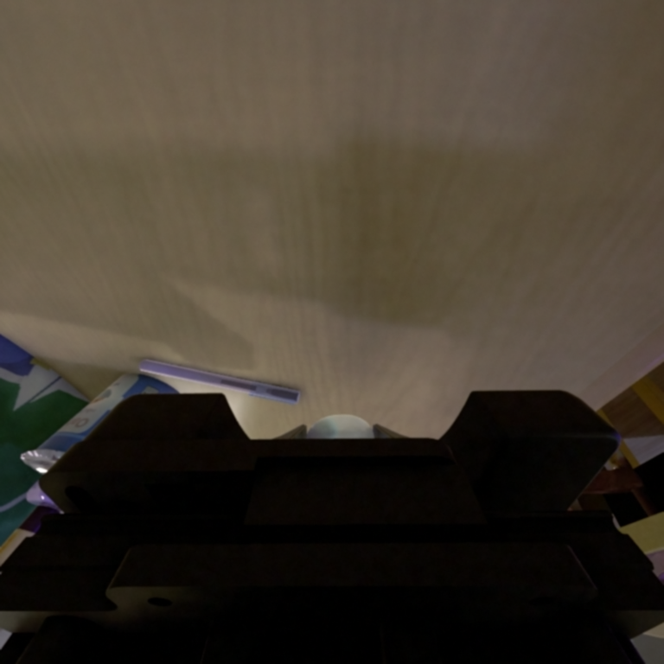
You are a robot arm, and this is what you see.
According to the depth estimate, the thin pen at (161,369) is 225 mm from the camera.
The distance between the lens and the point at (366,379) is 204 mm.
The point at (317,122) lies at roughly 106 mm from the camera.
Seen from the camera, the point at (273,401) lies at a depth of 245 mm.
